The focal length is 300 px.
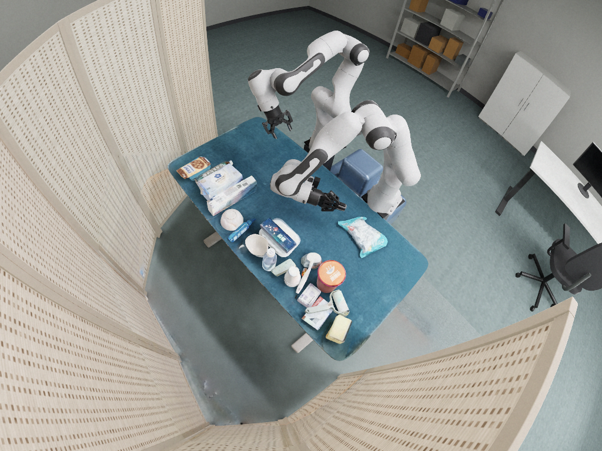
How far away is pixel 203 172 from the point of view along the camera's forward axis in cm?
153.1

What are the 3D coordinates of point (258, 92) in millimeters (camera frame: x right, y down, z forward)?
(-180, -562, 1155)

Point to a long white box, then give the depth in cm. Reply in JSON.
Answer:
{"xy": [223, 204], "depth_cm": 141.0}

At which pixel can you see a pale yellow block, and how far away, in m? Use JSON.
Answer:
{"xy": [344, 327], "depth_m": 1.149}

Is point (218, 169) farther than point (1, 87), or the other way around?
point (218, 169)

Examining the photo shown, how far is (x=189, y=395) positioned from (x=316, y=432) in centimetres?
96.1

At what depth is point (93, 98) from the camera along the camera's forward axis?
1.04 m

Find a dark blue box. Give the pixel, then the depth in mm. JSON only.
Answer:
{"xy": [276, 237], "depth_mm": 1282}

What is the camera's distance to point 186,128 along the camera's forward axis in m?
1.88

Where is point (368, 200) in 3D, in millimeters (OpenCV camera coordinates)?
(365, -134, 1562)

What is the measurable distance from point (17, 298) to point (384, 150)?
57.12 inches

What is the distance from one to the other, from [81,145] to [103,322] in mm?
775

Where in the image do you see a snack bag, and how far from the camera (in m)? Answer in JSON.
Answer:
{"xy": [368, 235], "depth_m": 1.419}

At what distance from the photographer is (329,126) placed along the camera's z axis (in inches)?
40.63

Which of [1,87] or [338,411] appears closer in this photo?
[1,87]

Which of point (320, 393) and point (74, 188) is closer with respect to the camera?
point (74, 188)

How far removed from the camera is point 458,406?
37.8 cm

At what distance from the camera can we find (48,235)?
0.71m

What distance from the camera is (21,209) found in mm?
575

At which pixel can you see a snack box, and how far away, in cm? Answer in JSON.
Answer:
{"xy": [201, 161], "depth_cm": 153.5}

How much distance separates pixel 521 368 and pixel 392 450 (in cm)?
26.9

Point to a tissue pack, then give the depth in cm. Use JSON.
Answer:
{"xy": [206, 187], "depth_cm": 138.7}

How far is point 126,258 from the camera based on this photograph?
1.58 m
